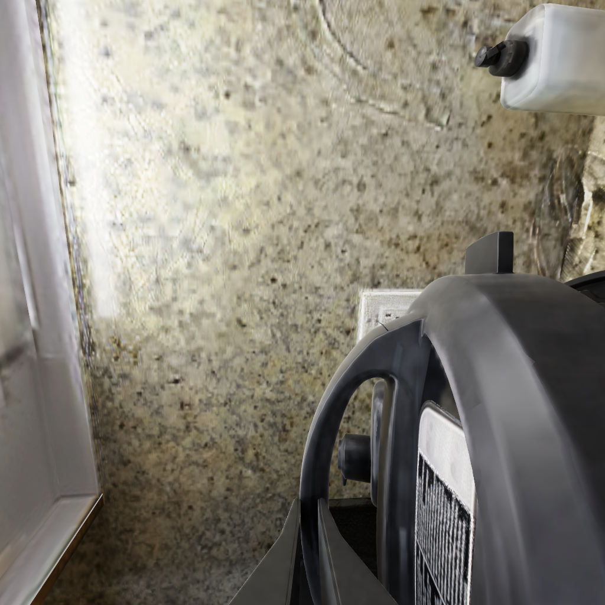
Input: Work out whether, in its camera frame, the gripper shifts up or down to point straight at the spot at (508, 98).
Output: Up
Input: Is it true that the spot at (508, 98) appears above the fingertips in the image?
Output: Yep
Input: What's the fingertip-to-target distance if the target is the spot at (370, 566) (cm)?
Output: 27.9 cm
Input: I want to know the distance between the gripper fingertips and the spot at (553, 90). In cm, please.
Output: 33.0 cm
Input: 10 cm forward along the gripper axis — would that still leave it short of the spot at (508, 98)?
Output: Nope
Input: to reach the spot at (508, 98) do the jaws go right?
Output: Yep
